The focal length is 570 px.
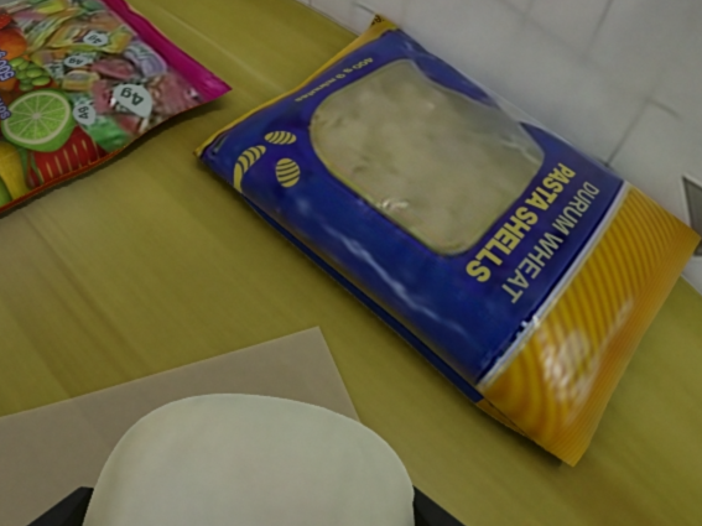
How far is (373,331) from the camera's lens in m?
0.29

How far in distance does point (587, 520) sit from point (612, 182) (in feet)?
0.61

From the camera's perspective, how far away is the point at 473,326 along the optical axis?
248 millimetres

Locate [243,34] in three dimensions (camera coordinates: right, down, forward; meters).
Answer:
(-0.078, -0.176, 0.407)

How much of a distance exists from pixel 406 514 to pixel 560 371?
175mm

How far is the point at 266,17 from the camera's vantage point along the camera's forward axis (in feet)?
1.39

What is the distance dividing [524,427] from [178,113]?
0.27 m

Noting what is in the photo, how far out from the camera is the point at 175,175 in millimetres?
322

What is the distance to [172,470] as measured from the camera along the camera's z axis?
80 mm

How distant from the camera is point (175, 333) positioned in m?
0.27

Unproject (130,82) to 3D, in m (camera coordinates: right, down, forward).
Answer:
(-0.130, -0.110, 0.315)

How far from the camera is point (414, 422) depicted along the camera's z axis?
265 millimetres

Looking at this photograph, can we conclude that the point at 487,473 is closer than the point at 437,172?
Yes

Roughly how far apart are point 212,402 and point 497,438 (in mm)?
210

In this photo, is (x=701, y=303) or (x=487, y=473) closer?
(x=487, y=473)

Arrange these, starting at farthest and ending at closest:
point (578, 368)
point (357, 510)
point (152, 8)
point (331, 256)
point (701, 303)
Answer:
point (152, 8)
point (701, 303)
point (331, 256)
point (578, 368)
point (357, 510)

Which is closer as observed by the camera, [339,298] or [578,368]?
[578,368]

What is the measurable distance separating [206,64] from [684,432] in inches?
15.40

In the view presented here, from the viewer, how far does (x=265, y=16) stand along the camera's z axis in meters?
0.42

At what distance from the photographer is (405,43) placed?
37.2cm

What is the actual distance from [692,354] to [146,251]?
1.092 ft

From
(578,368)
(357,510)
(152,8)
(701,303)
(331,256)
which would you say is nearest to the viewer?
(357,510)

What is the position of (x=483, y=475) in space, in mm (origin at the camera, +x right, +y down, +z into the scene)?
(66, 100, 256)
